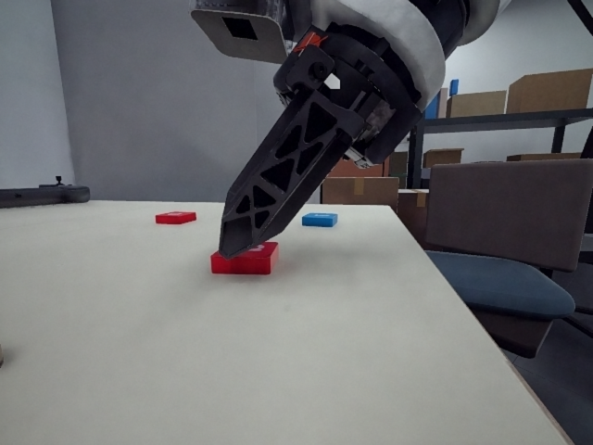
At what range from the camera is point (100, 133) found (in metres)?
0.643

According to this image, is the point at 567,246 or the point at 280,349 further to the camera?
the point at 567,246

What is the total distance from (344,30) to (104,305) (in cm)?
14.9

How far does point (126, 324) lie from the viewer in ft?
0.289

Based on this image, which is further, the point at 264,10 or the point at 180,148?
the point at 180,148

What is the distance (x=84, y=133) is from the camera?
0.658 m

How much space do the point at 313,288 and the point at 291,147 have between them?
6.2cm

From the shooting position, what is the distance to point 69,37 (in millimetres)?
625

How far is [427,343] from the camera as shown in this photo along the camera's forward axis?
0.076 m

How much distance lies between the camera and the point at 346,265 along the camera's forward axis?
0.143m

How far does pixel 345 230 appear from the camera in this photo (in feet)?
0.774

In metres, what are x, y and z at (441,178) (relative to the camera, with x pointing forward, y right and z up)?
(1.007, 0.580, 0.176)

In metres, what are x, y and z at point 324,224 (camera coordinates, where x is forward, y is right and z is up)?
(0.250, 0.028, -0.002)

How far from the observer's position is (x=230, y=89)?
0.531 m

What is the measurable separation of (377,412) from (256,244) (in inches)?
2.75

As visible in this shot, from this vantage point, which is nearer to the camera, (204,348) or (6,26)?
(204,348)
